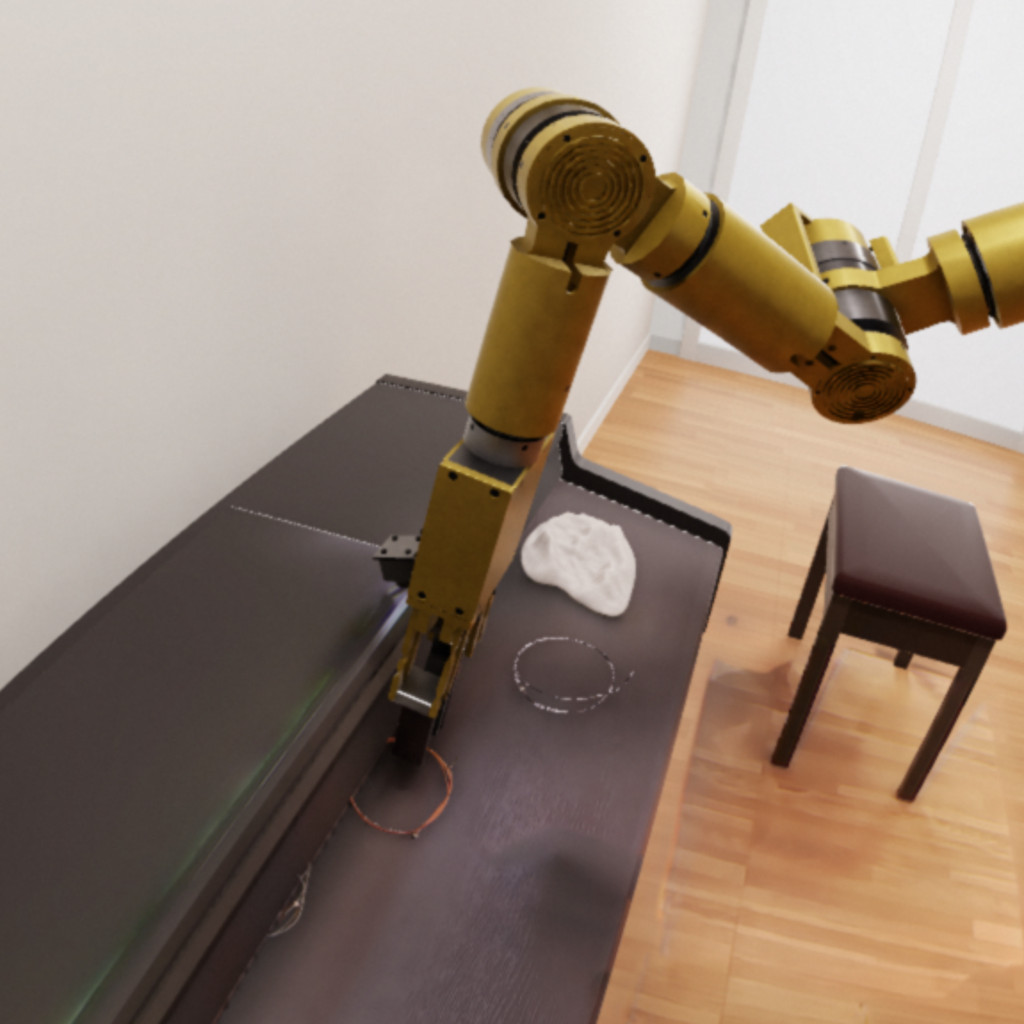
<question>I'd like the distance from the camera to the white cloth. Answer in a sentence.</question>
<answer>The camera sees the white cloth at a depth of 82.8cm.</answer>
<question>How wide is the white cloth, for grasping purposes? Answer in a sentence.</question>
<answer>A grasp on the white cloth requires a jaw opening of about 11.0cm.</answer>
<question>The bench at <896, 590> and the white cloth at <577, 561>: distance? Answer in a sentence.</question>
<answer>The segment joining the bench at <896, 590> and the white cloth at <577, 561> has a length of 84.9cm.</answer>
